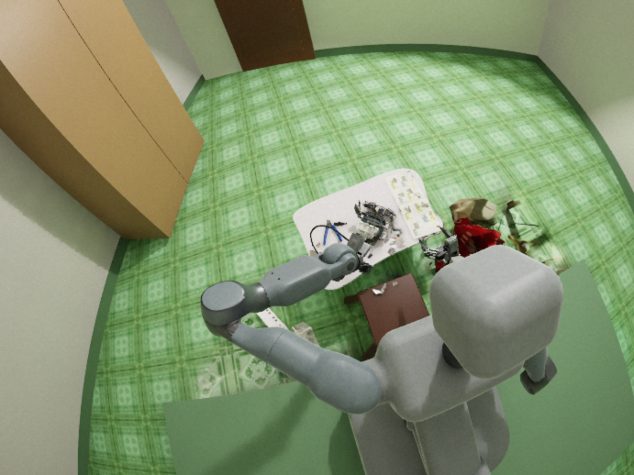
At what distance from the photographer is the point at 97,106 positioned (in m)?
1.042

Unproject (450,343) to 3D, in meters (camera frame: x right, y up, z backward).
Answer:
(0.164, -0.129, -0.312)

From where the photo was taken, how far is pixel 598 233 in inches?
47.97

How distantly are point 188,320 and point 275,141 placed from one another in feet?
4.430

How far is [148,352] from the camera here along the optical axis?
1.381 metres

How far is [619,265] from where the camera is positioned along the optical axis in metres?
1.088

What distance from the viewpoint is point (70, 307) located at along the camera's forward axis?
4.086 ft

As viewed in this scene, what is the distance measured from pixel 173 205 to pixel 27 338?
4.199 ft

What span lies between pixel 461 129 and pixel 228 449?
2.401 meters

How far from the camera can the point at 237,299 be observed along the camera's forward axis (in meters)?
0.599

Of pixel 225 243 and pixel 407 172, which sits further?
pixel 225 243

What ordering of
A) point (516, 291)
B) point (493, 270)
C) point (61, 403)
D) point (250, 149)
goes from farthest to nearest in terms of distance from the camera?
point (250, 149)
point (61, 403)
point (493, 270)
point (516, 291)

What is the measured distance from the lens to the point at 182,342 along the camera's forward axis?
1.386 metres

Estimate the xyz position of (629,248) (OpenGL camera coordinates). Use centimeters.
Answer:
(209.9, -8.1, -110.5)

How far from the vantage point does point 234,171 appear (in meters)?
1.928

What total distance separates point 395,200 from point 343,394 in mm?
964

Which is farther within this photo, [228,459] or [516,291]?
[228,459]
